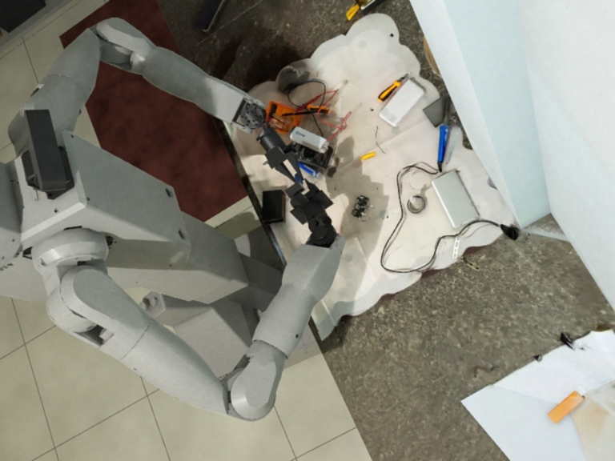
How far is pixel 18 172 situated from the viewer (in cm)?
146.9

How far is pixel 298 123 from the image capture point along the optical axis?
215.6 centimetres

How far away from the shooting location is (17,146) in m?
1.589

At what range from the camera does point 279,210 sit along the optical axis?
2.077 meters

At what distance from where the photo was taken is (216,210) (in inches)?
119.99

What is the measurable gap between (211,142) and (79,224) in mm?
1724

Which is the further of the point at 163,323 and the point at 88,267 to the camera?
the point at 163,323

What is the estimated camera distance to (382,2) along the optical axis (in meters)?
2.148

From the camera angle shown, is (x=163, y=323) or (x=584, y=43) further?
(x=163, y=323)

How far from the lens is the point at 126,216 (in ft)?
5.001

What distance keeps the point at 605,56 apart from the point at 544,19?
6.16 inches

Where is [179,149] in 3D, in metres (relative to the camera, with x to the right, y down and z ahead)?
(-0.573, -0.364, 3.189)

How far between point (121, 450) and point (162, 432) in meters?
0.209

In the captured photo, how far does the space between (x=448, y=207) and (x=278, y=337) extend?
2.025ft

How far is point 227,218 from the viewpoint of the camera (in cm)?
303.0

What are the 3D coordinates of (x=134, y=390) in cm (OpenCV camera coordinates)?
(-72.6, 67.6, 299.4)
